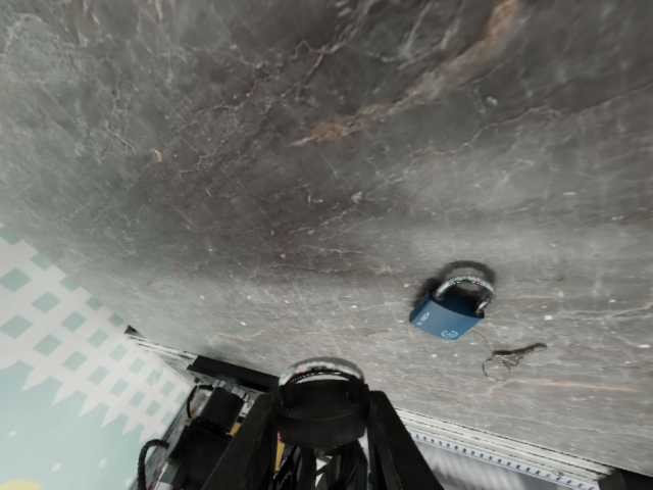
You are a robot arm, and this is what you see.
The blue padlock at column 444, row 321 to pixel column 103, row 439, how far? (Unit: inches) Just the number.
30.3
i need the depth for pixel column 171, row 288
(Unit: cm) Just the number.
33.6
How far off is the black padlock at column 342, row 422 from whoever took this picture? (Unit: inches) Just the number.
3.4
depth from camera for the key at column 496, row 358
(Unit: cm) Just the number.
21.1
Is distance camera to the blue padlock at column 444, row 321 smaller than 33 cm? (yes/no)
yes
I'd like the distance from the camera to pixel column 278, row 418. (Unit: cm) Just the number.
8.5
